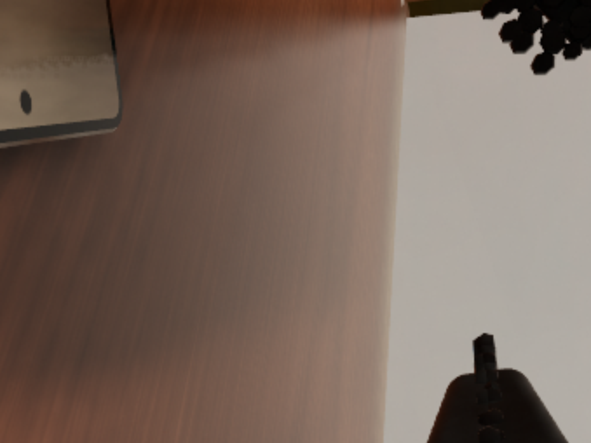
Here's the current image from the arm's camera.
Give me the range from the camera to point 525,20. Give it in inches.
5.0 in
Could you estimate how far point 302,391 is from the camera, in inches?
13.9 in
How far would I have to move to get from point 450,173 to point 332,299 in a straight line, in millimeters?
220 mm
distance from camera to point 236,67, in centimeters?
30.9 cm
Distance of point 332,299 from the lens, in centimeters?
41.1 cm
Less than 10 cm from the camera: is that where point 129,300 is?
no
